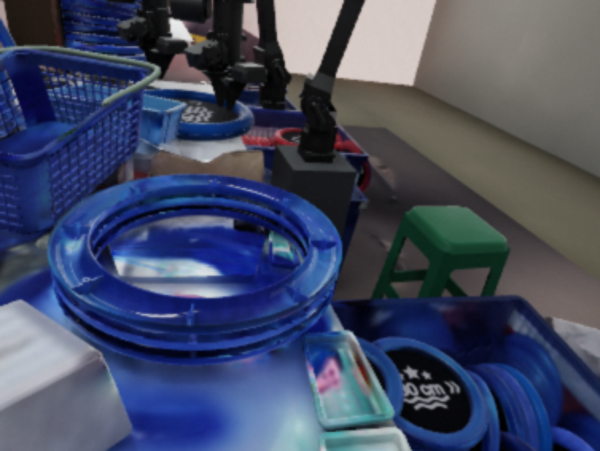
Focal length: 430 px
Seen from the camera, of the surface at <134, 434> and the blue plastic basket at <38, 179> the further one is the blue plastic basket at <38, 179>.
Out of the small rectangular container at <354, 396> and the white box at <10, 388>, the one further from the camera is the small rectangular container.
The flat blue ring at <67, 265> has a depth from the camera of 0.421 m.
